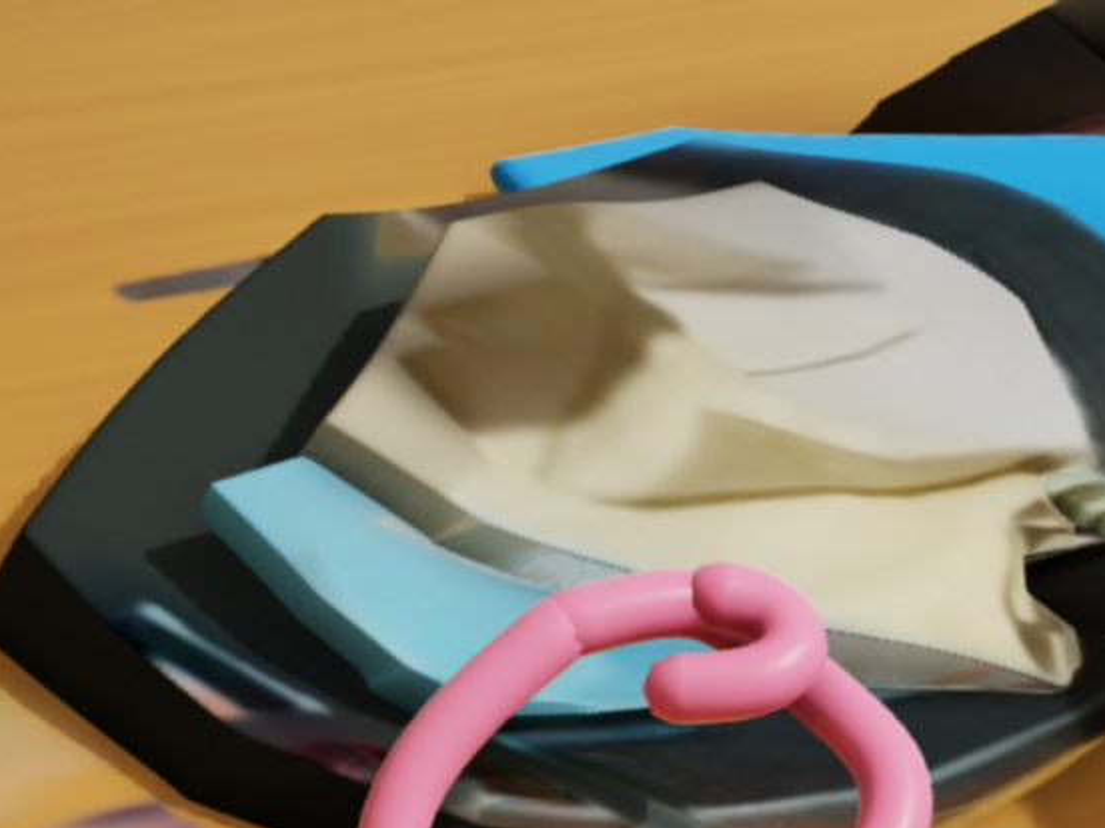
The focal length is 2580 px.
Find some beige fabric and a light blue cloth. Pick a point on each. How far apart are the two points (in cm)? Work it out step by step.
Beige fabric: pixel (883, 473), depth: about 56.8 cm
Light blue cloth: pixel (373, 589), depth: about 51.0 cm
Gap in the image plane: about 11.9 cm
Depth gap = 56.8 - 51.0 = 5.8 cm
Straight-line distance = sqrt(gap in the image plane^2 + depth gap^2) = sqrt(11.9^2 + 5.8^2) = 13.2 cm
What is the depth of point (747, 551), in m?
0.52
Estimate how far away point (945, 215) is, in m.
0.61
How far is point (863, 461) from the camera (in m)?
0.57
